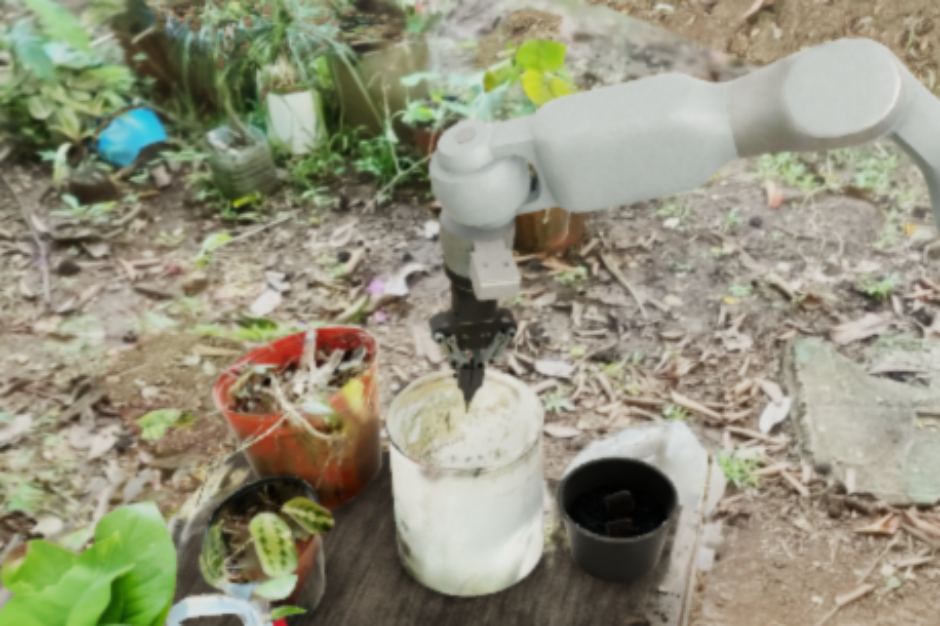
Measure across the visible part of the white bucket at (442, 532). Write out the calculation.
Physical span ~ 17.4 cm
Edge pixels: (392, 481), (543, 481)
Span in pixels = 543 - 392 = 151 px
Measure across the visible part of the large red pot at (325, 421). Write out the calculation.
Physical span ~ 19.6 cm
Edge pixels: (226, 418), (379, 418)
Span in pixels = 379 - 226 = 153 px
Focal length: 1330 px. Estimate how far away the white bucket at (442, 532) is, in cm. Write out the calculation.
Depth = focal length * physical span / span in pixels = 1330 * 17.4 / 151 = 153.3 cm
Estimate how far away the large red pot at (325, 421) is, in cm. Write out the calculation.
Depth = focal length * physical span / span in pixels = 1330 * 19.6 / 153 = 170.4 cm
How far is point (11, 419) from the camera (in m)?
2.856
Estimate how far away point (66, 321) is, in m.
3.166
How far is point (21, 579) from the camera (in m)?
1.268
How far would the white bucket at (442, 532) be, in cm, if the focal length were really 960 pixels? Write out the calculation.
Depth = focal length * physical span / span in pixels = 960 * 17.4 / 151 = 110.6 cm
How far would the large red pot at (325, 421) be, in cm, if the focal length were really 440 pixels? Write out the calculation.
Depth = focal length * physical span / span in pixels = 440 * 19.6 / 153 = 56.4 cm
